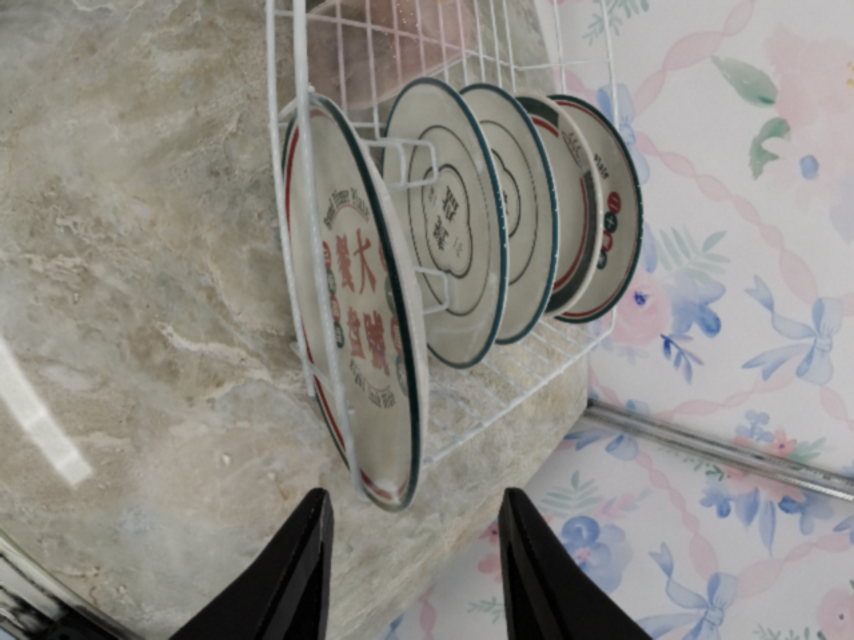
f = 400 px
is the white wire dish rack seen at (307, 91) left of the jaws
yes

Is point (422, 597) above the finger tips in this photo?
No.

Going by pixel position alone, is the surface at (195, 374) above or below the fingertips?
The surface at (195, 374) appears above the fingertips in the shot.

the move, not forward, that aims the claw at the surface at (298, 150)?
Before approaching the surface at (298, 150), the arm must first move 6.4 cm left and 7.7 cm up.

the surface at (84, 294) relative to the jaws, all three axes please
Along the gripper's own axes, the surface at (84, 294) is offset from the fingertips by 19.5 cm left, 2.0 cm up and 10.1 cm forward.

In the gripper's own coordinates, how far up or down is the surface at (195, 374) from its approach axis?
The TCP, moving up or down in the end effector's frame to center on the surface at (195, 374), needs to go 5.3 cm down.

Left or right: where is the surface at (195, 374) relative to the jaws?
With the gripper as reference, the surface at (195, 374) sits to the left.

